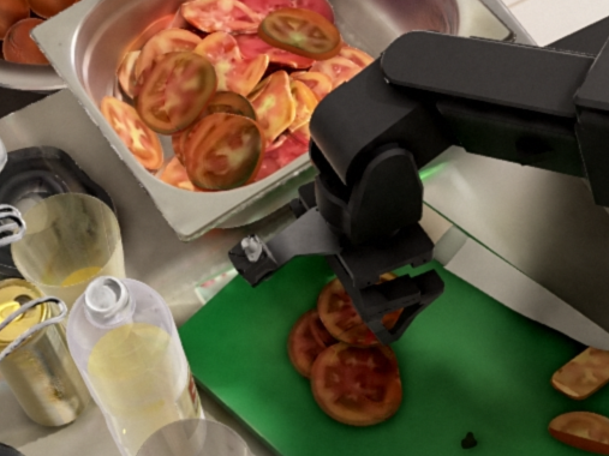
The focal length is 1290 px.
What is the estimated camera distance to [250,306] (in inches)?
41.89

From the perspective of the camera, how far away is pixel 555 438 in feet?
3.258

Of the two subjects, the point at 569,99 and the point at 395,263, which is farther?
the point at 395,263

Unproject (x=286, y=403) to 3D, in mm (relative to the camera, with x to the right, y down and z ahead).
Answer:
(-14, 139, 1018)

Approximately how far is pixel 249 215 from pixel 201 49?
0.565ft

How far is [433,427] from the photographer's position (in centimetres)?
100.2

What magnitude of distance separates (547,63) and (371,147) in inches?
4.95

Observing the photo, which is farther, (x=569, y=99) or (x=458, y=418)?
(x=458, y=418)

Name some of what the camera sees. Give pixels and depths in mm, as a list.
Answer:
- kitchen knife (478, 262): 1061 mm

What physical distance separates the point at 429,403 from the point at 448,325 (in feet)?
0.228

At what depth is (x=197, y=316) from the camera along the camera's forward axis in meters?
1.062

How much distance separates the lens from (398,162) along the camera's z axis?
0.878m

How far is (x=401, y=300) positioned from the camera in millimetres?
942

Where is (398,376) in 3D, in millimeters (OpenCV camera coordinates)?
(73, 116, 1015)

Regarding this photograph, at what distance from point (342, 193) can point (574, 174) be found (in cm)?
16.0

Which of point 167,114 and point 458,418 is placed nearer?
point 458,418

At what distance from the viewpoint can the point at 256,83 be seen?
1143 millimetres

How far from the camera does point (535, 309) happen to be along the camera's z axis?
103.7cm
